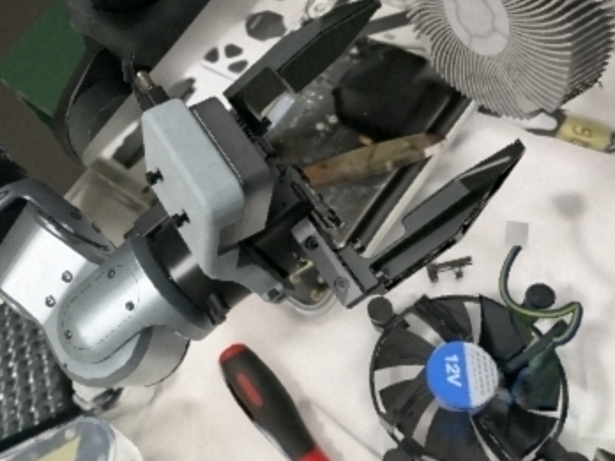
Give the depth of the red handled screwdriver @ (267, 394) relative to the camera. Report lengths in centimetres. Digits only.
=> 39.0
Say the depth of point (363, 39). Report lengths in centimetres. Digits only.
=> 49.8
I'd like to know the distance between the red handled screwdriver @ (267, 394) and the silver round finned heatsink @ (515, 18). Report lengths in centimetres. Digits only.
=> 24.5
the silver round finned heatsink @ (515, 18) vs the black cpu cooler fan @ (495, 419), which is further away
=> black cpu cooler fan
Tell me the distance from the camera to point (280, 120). Report lengths in centimetres. Digits only.
=> 48.4
Which is at a greater distance from the camera, point (57, 115) or point (402, 242)?
=> point (57, 115)
